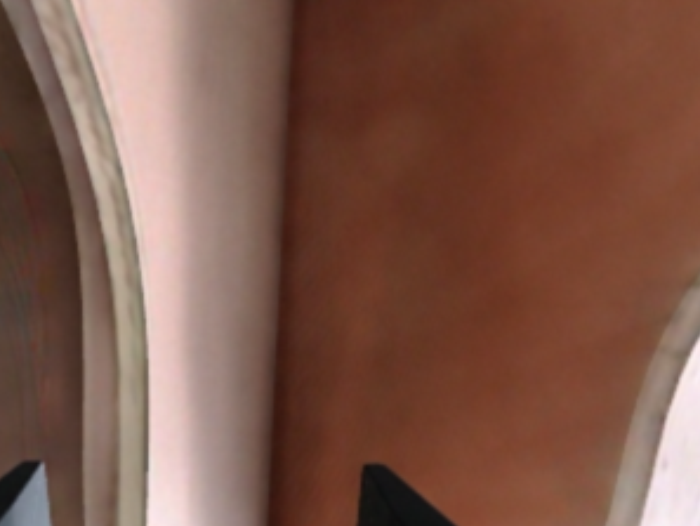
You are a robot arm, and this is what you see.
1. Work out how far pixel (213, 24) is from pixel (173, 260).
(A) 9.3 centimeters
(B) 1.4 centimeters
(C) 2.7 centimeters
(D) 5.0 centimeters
(A) 9.3 centimeters
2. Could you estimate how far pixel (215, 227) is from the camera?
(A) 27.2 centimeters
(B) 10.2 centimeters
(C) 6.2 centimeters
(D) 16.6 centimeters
(A) 27.2 centimeters
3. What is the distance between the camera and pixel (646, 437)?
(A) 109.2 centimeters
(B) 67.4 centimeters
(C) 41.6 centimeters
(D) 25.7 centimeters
(D) 25.7 centimeters
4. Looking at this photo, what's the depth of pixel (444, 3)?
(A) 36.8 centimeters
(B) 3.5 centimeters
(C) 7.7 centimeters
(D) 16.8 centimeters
(A) 36.8 centimeters
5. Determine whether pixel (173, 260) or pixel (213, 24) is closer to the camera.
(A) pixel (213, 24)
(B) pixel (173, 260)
(B) pixel (173, 260)
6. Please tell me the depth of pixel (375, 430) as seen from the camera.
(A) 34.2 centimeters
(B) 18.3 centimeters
(A) 34.2 centimeters
